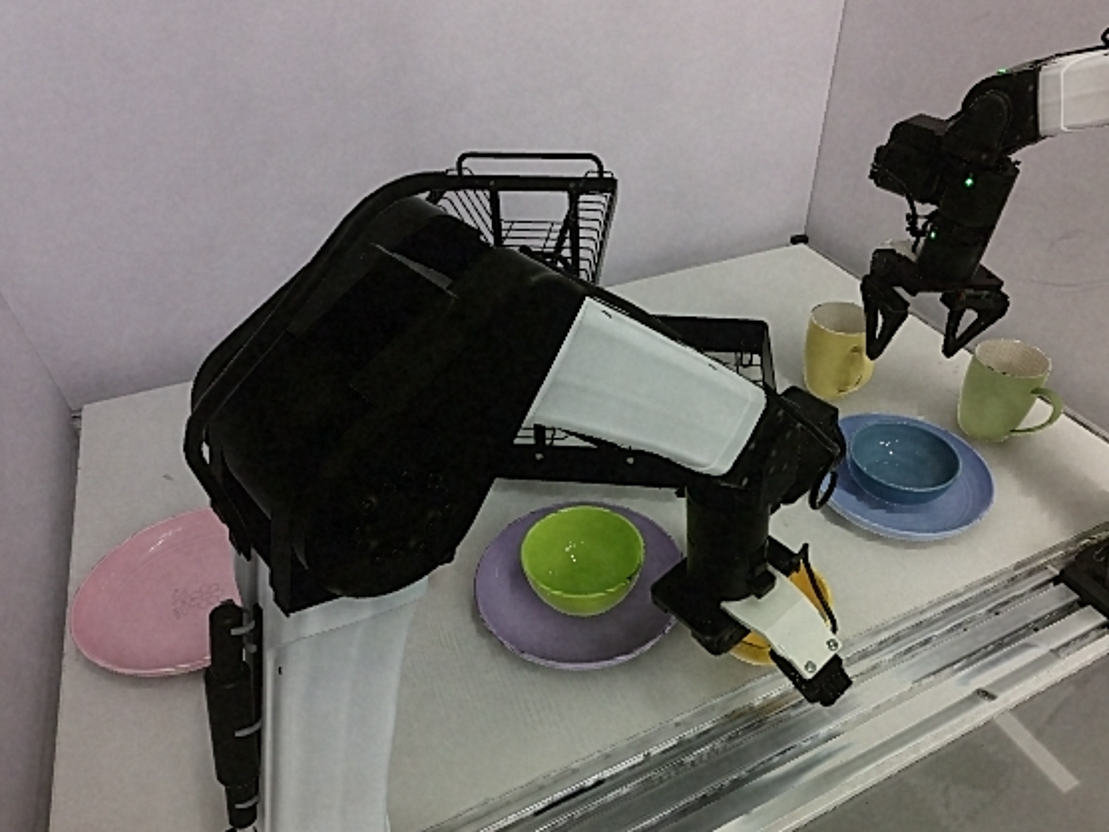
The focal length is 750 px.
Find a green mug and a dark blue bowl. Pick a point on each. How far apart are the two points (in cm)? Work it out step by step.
Green mug: at (1008, 401), depth ≈ 84.1 cm
Dark blue bowl: at (875, 456), depth ≈ 85.3 cm
Offset across the image ≈ 15.9 cm
Depth offset = 85.3 - 84.1 = 1.2 cm
Distance = √(offset across the image² + depth offset²) = √(15.9² + 1.2²) = 15.9 cm
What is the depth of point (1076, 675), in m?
0.655
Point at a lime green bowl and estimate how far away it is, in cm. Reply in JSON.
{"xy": [598, 570], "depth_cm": 72.6}
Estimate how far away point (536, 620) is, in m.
0.690
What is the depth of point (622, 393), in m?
0.320
